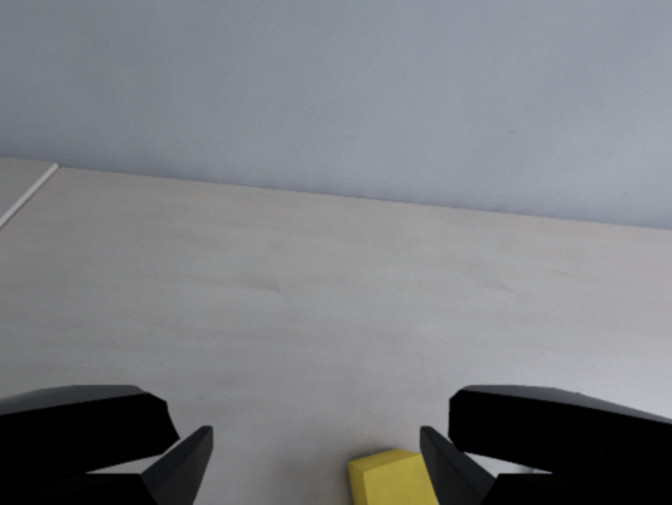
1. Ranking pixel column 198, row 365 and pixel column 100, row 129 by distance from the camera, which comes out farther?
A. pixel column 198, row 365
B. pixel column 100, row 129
B
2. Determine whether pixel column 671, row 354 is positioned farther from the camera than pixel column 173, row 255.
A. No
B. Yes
B
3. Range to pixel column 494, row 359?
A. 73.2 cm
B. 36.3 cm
B
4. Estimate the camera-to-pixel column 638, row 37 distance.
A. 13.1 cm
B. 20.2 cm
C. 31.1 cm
C
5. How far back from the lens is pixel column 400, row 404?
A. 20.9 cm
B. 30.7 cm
B
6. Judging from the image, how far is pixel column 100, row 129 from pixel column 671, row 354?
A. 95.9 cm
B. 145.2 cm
A
